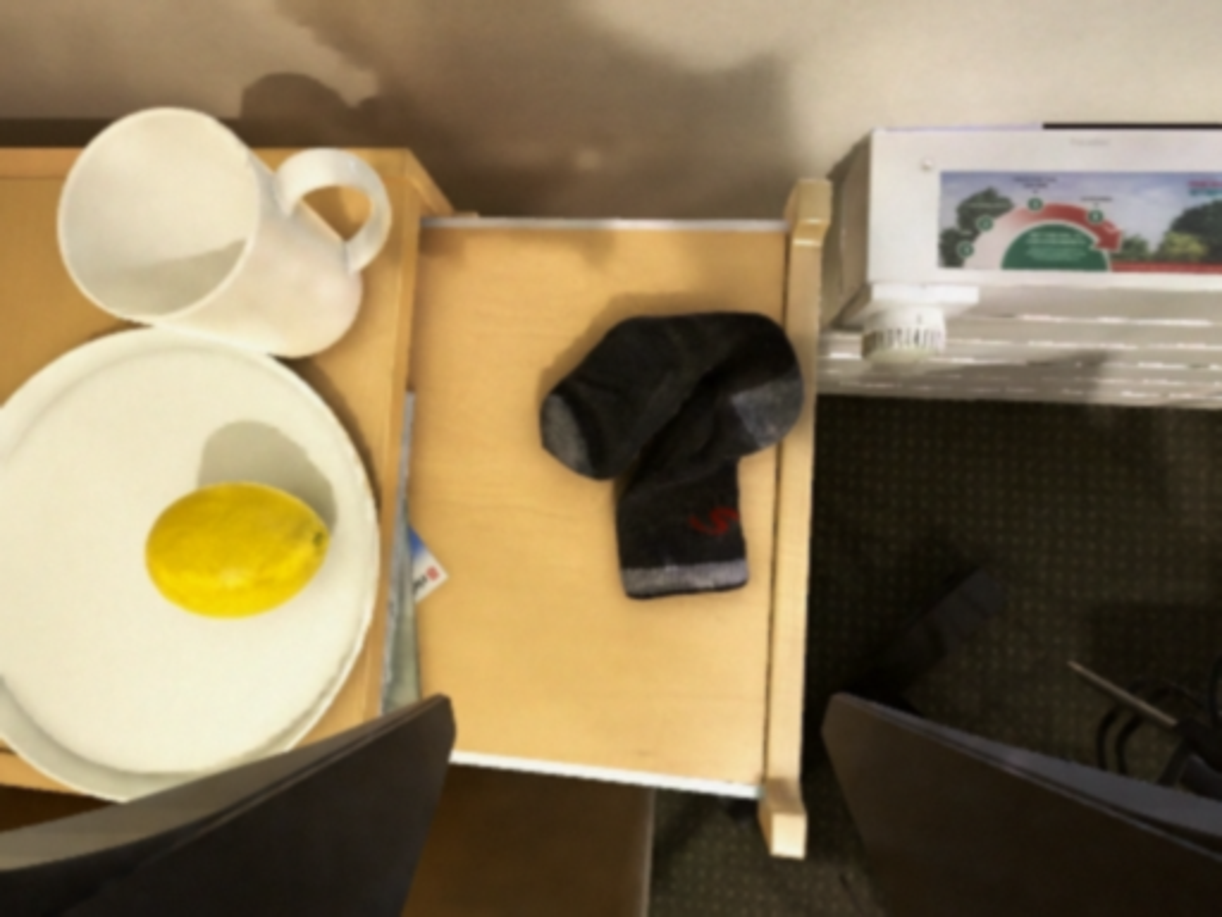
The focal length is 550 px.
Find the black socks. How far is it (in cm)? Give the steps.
Pixel: (695, 466)
Edges: (666, 315), (683, 594)
Size in pixels = √((683 - 666)² + (594 - 315)²) = 280 px
Real size ≈ 16.1 cm
Depth = focal length × real size / size in pixels = 550 × 16.1 / 280 = 31.6 cm
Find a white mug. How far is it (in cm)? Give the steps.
Pixel: (244, 271)
Edges: (192, 334), (243, 143)
Size in pixels = √((243 - 192)² + (334 - 143)²) = 198 px
Real size ≈ 8.4 cm
Depth = focal length × real size / size in pixels = 550 × 8.4 / 198 = 23.3 cm
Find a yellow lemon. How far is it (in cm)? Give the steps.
Pixel: (275, 540)
Edges: (236, 482), (236, 618)
Size in pixels = 618 - 482 = 136 px
Real size ≈ 6.6 cm
Depth = focal length × real size / size in pixels = 550 × 6.6 / 136 = 26.7 cm
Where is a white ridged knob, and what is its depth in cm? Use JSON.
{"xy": [917, 337], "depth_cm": 42.5}
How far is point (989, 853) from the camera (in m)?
0.064
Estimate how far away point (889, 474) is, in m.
0.976
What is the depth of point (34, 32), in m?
0.387
